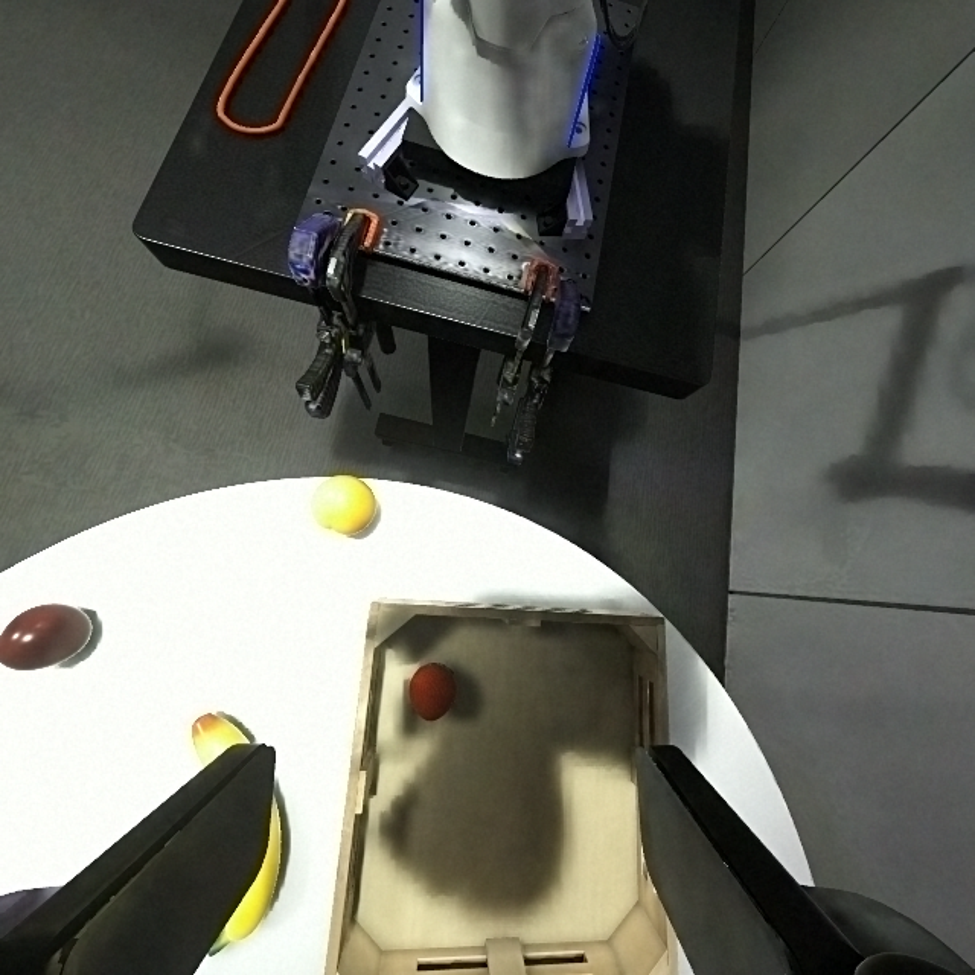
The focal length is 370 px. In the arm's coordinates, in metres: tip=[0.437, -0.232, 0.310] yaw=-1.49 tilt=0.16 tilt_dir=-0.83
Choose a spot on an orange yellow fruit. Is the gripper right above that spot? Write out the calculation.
Orange yellow fruit: at (357, 501)
Going straight down, the gripper lands at: (444, 613)
Offset right in the picture: about -0.085 m
Offset up in the picture: about 0.103 m
Picture right, in the arm's axes = (cos(yaw), sin(yaw)) = (cos(-1.49), sin(-1.49)) = (0.081, -0.997)
Picture up, in the arm's axes = (-sin(yaw), cos(yaw)) = (0.997, 0.081)
Move = offset right * picture right + offset up * picture up = -0.085 * (0.081, -0.997) + 0.103 * (0.997, 0.081) = (0.096, 0.093) m
New position = tip + move = (0.437, -0.232) + (0.096, 0.093) = (0.533, -0.139) m
Distance to move = sqrt(0.096^2 + 0.093^2) = 0.134 m
Lined up (within 0.02 m)? 0.134 >= 0.02, so no
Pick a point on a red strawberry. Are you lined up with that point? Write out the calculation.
Red strawberry: at (437, 698)
Going straight down, the gripper lands at: (444, 613)
Offset right in the picture: about -0.004 m
Offset up in the picture: about -0.072 m
Picture right, in the arm's axes = (cos(yaw), sin(yaw)) = (cos(-1.49), sin(-1.49)) = (0.081, -0.997)
Picture up, in the arm's axes = (-sin(yaw), cos(yaw)) = (0.997, 0.081)
Move = offset right * picture right + offset up * picture up = -0.004 * (0.081, -0.997) + (-0.072) * (0.997, 0.081) = (-0.072, -0.002) m
New position = tip + move = (0.437, -0.232) + (-0.072, -0.002) = (0.365, -0.234) m
Distance to move = sqrt((-0.072)^2 + (-0.002)^2) = 0.072 m
Lined up (within 0.02 m)? 0.072 >= 0.02, so no
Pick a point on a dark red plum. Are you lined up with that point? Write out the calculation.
Dark red plum: at (32, 632)
Going straight down, the gripper lands at: (444, 613)
Offset right in the picture: about -0.334 m
Offset up in the picture: about -0.010 m
Picture right, in the arm's axes = (cos(yaw), sin(yaw)) = (cos(-1.49), sin(-1.49)) = (0.081, -0.997)
Picture up, in the arm's axes = (-sin(yaw), cos(yaw)) = (0.997, 0.081)
Move = offset right * picture right + offset up * picture up = -0.334 * (0.081, -0.997) + (-0.010) * (0.997, 0.081) = (-0.037, 0.332) m
New position = tip + move = (0.437, -0.232) + (-0.037, 0.332) = (0.400, 0.100) m
Distance to move = sqrt((-0.037)^2 + 0.332^2) = 0.334 m
Lined up (within 0.02 m)? 0.334 >= 0.02, so no
